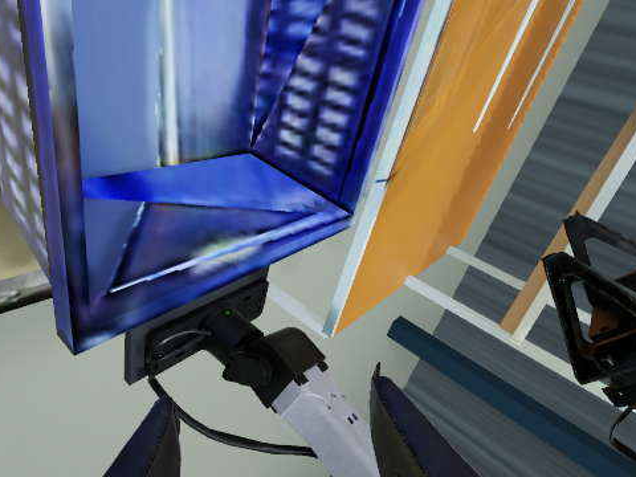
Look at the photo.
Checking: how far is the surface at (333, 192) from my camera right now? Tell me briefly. About 40.7 centimetres.
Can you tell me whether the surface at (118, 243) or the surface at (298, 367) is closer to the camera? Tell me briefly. I'd say the surface at (118, 243).
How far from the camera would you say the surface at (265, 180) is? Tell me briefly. The camera is 40.6 centimetres from the surface at (265, 180).
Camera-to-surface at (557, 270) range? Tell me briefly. 26.8 centimetres.
